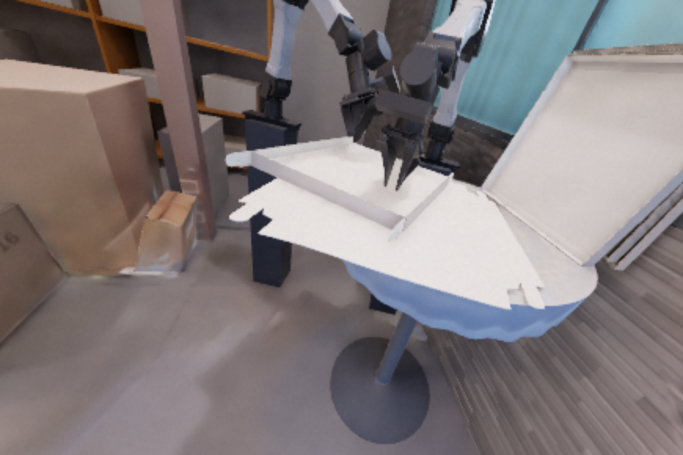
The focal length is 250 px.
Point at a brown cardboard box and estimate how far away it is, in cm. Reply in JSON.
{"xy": [162, 232], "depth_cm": 108.0}
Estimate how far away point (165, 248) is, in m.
1.137
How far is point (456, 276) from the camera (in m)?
0.364
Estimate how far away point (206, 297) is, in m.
1.157
